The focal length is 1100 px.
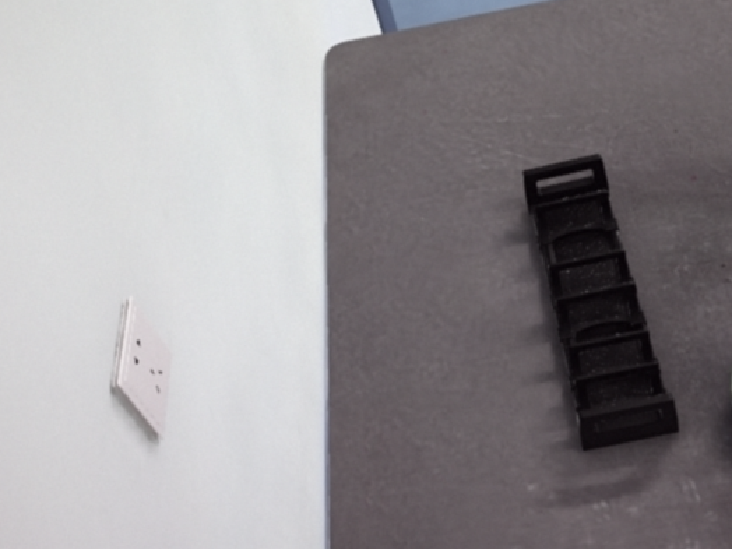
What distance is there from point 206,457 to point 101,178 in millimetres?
282

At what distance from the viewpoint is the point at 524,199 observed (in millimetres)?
1614

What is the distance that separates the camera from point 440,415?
143.1cm

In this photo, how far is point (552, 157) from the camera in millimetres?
1650

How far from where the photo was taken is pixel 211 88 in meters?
1.246

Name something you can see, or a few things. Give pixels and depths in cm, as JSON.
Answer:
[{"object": "black plate rack", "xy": [618, 415], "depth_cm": 128.7}]

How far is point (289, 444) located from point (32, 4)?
63.7 cm

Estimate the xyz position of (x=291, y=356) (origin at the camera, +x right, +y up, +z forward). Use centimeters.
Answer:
(-9.2, -10.2, 137.8)

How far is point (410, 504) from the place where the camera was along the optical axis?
1.366 metres

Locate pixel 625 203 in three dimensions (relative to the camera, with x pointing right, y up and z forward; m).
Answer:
(0.371, 0.102, 1.562)

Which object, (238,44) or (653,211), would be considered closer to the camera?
(238,44)

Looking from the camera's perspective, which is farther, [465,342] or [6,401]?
[465,342]

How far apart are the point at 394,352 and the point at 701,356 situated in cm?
40.7

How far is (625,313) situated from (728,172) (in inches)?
11.34

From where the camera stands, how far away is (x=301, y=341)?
1438 millimetres

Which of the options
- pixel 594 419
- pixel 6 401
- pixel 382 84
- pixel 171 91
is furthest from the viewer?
pixel 382 84

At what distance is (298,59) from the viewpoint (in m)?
1.730

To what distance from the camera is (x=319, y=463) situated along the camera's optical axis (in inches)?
55.91
